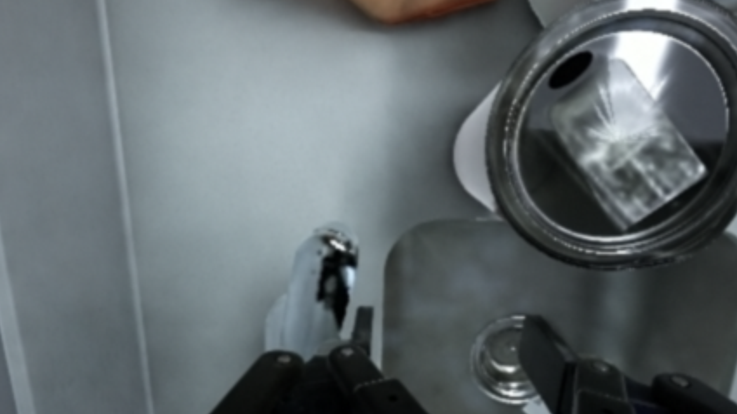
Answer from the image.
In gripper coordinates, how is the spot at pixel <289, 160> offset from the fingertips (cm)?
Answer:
Left: 9.6 cm / up: 6.6 cm / forward: 13.3 cm
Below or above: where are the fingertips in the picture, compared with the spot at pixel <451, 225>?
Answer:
Below
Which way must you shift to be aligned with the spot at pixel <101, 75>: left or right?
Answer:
Left
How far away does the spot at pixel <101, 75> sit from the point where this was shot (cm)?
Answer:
About 27.6 cm
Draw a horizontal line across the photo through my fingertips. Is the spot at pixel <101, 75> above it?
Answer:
Yes
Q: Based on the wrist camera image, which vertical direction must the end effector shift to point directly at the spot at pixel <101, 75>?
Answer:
Up
